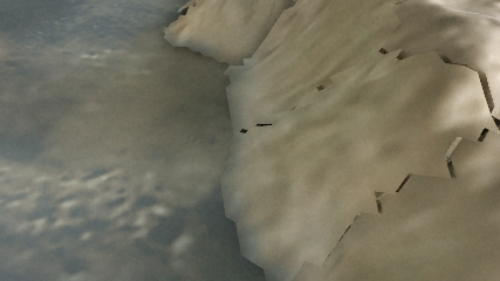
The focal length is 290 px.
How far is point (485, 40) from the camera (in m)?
0.076
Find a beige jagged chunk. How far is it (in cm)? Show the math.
Pixel: (365, 132)
Edges: (236, 228), (469, 69)
Size in pixels = √((469 - 236)² + (228 - 69)²) = 282 px
True size ≈ 7.6 cm
Depth = focal length · true size / size in pixels = 290 · 7.6 / 282 = 7.8 cm
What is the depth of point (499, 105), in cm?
6.9
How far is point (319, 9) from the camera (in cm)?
12.0
